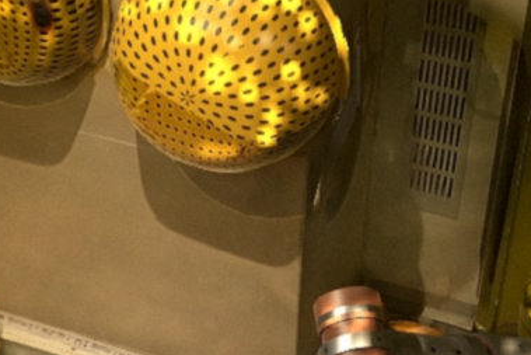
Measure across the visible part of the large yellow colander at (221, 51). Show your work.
True size ≈ 21.0 cm
Edge pixels: (115, 86), (336, 15)
Size in pixels = sqrt((336 - 115)^2 + (86 - 15)^2) = 232 px
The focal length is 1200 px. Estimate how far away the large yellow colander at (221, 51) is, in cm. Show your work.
Distance from the camera = focal length * true size / size in pixels = 1200 * 21.0 / 232 = 108.6 cm
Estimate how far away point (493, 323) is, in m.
1.50
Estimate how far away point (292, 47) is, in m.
1.04
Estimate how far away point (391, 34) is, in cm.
135.3
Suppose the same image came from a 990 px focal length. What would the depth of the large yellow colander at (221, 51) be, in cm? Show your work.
Distance from the camera = focal length * true size / size in pixels = 990 * 21.0 / 232 = 89.6 cm
